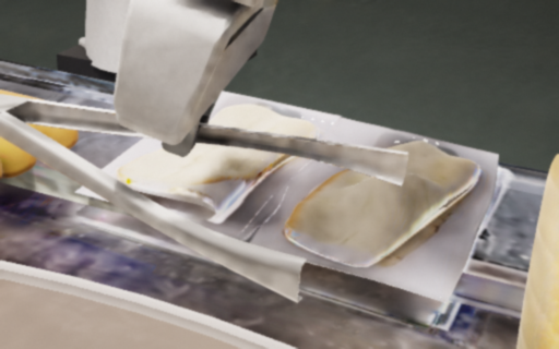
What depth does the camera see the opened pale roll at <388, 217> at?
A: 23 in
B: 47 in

A

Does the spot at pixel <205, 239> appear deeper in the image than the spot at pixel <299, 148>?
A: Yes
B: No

B

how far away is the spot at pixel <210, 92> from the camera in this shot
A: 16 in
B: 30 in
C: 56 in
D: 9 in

A

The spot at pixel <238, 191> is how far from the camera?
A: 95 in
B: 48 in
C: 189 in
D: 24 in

D

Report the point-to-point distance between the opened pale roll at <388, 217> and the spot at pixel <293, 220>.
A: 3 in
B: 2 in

A

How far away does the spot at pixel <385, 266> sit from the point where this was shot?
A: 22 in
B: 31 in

A

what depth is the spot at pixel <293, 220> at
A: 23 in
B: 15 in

A

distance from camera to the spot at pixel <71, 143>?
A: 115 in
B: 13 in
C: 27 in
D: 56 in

C

